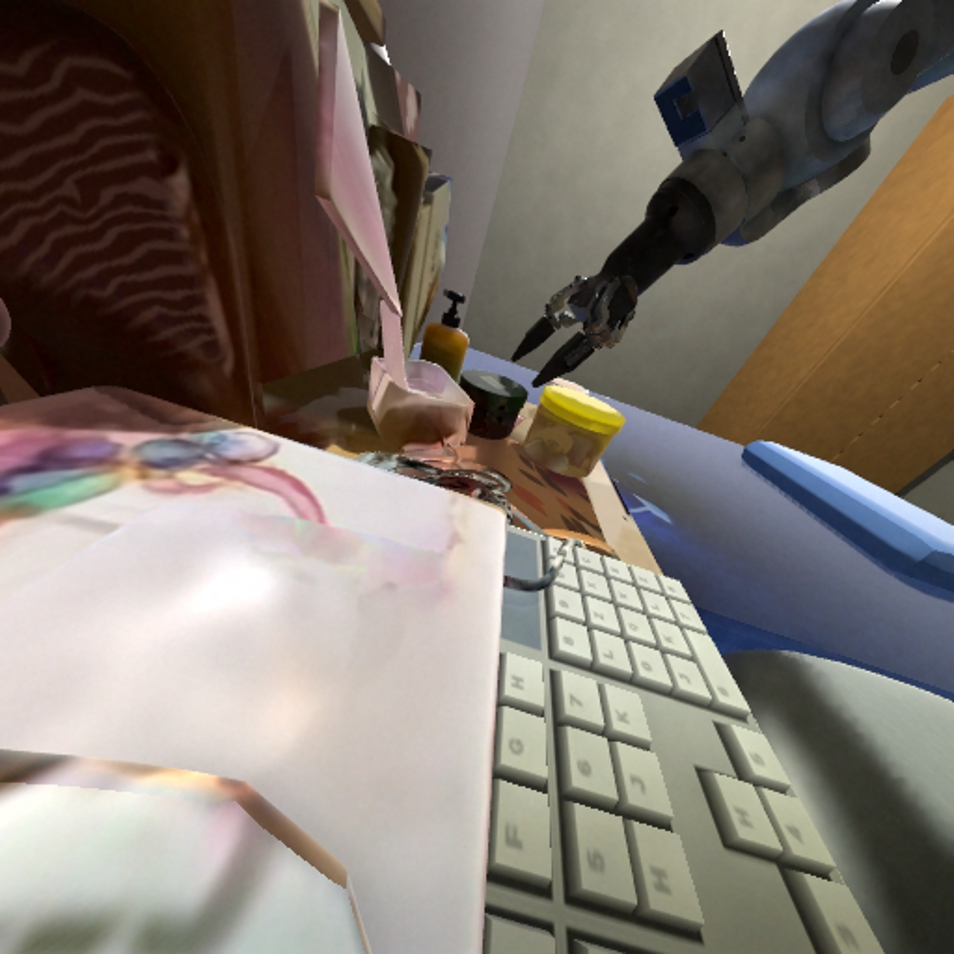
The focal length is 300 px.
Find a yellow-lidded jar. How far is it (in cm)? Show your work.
Pixel: (554, 436)
Edge pixels: (529, 429), (599, 460)
Size in the image = sqrt((599 - 529)^2 + (460 - 429)^2) = 77 px
Actual size ≈ 8.5 cm
Depth = focal length * actual size / size in the image = 300 * 8.5 / 77 = 33.1 cm
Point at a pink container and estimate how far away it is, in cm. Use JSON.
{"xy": [418, 416], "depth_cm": 25.7}
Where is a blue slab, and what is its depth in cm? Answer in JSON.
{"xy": [885, 537], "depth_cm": 72.3}
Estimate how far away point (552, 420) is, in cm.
31.2
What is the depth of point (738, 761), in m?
0.119
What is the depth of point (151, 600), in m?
0.084
